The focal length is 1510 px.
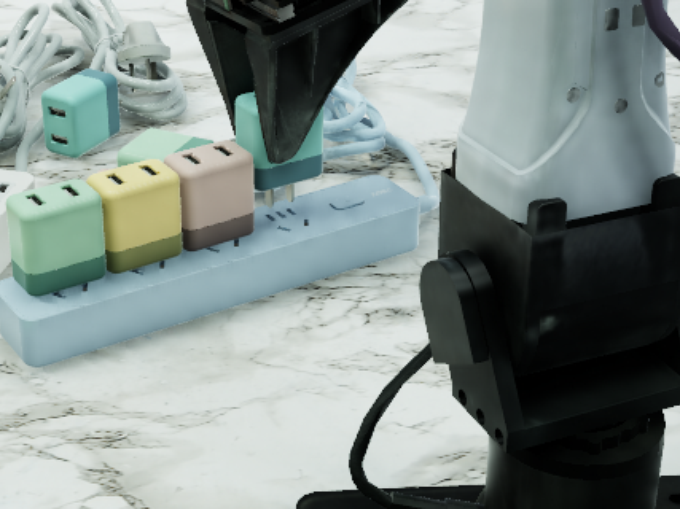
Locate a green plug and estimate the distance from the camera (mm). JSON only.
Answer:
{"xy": [64, 210], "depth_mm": 705}

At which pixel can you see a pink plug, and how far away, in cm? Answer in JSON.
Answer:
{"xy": [220, 191], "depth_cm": 75.0}

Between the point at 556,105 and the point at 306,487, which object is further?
the point at 306,487

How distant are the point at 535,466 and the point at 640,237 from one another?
0.09 m

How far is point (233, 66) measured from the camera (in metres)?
0.76

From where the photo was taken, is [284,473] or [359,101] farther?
[359,101]

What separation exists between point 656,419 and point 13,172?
423 millimetres

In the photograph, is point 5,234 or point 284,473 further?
point 5,234

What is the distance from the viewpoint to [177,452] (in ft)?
2.17

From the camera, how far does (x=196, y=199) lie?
744mm

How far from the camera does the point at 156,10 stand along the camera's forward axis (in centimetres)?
114.7

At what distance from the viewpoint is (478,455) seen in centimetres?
66.2

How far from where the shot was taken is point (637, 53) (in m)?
0.48

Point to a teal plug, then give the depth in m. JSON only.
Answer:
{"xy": [91, 113], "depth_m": 0.914}

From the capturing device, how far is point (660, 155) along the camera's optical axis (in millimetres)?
504

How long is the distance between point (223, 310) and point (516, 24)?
319 millimetres

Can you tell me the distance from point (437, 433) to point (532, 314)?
0.19 meters

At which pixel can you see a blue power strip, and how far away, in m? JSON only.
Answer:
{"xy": [134, 304], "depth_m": 0.731}

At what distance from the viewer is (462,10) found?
1152 mm

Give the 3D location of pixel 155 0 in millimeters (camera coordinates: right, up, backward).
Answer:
(-143, 197, -1165)

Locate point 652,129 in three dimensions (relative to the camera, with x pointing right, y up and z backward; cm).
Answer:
(10.3, 4.1, -49.8)

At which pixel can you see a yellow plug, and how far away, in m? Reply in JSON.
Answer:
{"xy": [153, 196], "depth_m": 0.729}
